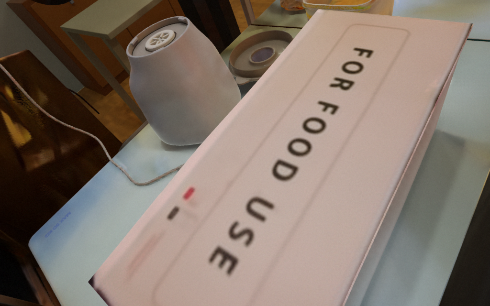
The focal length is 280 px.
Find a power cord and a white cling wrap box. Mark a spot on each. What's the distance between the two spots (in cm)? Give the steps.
Power cord: at (105, 149), depth: about 53.5 cm
White cling wrap box: at (301, 151), depth: about 20.7 cm
Offset in the image plane: about 31.2 cm
Depth offset = 53.5 - 20.7 = 32.8 cm
Distance = sqrt(offset in the image plane^2 + depth offset^2) = sqrt(31.2^2 + 32.8^2) = 45.3 cm
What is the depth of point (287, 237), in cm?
17.2
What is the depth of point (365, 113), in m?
0.214
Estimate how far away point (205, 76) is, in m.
0.388
